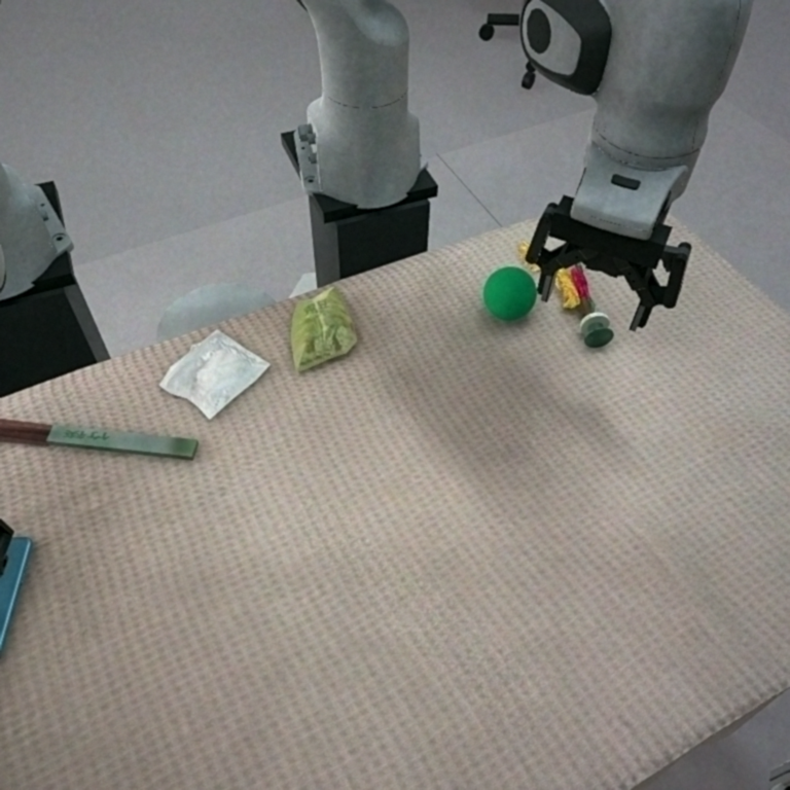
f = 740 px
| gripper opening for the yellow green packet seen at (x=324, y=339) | 8 centimetres |
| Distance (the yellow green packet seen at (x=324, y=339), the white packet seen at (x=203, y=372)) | 14 centimetres |
